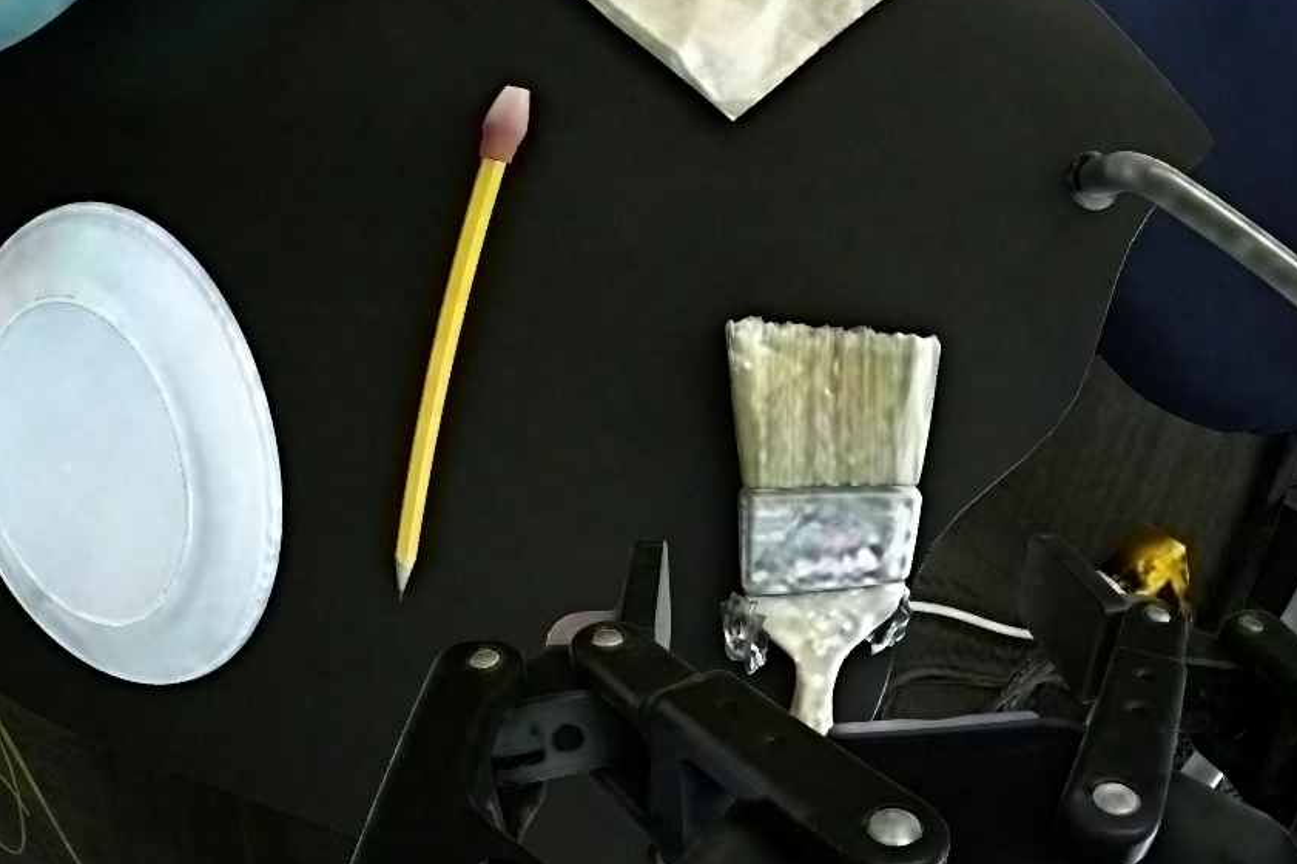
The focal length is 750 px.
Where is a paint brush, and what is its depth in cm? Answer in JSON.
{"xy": [830, 548], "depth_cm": 22.2}
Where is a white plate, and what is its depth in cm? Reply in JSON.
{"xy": [164, 459], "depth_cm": 19.5}
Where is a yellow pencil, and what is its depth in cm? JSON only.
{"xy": [503, 138], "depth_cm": 17.8}
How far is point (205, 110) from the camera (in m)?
0.171
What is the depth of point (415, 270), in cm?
19.8
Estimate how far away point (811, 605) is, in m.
0.229
